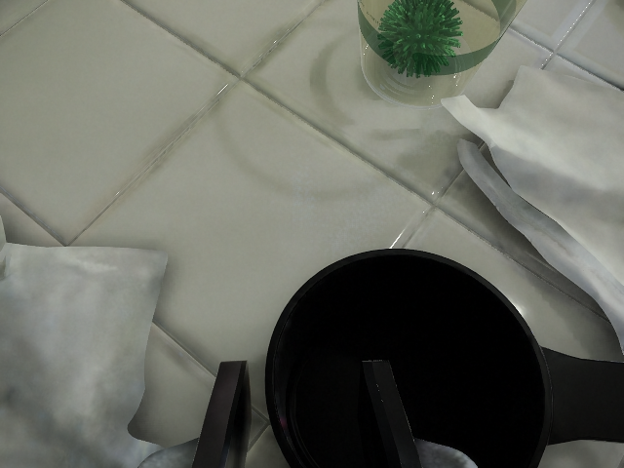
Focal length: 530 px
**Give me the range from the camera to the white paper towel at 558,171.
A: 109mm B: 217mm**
B

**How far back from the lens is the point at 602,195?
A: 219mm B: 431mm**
A

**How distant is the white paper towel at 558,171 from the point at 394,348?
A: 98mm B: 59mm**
A

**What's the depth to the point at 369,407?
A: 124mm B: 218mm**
A

